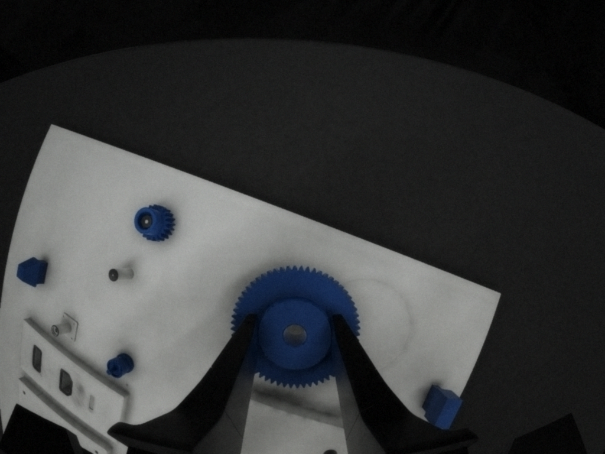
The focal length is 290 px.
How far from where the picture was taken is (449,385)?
16.3 cm

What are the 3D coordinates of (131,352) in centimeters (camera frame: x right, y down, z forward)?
(-11.6, 8.5, 16.5)

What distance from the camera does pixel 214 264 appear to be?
0.561 feet

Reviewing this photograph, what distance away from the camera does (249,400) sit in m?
0.109

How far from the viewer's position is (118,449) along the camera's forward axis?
0.155 m

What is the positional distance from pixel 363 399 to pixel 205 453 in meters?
0.052

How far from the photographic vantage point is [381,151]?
0.605ft

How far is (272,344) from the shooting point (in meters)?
0.124

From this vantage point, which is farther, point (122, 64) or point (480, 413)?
point (122, 64)

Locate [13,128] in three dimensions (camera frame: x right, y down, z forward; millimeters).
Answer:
(-302, -103, 189)

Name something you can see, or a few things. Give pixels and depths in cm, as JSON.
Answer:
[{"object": "small blue gear", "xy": [165, 225], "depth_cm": 16.3}, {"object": "small blue cylinder", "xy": [122, 359], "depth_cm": 15.7}, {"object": "blue block", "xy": [38, 270], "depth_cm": 15.8}, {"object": "large blue gear", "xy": [283, 301], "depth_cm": 12.6}]

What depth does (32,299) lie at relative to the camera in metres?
0.167

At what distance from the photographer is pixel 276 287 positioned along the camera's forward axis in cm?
13.7

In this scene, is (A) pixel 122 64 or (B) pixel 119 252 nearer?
(B) pixel 119 252

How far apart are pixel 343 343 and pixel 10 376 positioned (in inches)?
12.61

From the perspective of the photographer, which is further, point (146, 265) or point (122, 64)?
point (122, 64)

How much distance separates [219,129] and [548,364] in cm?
32.1

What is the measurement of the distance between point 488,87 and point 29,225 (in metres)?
0.401
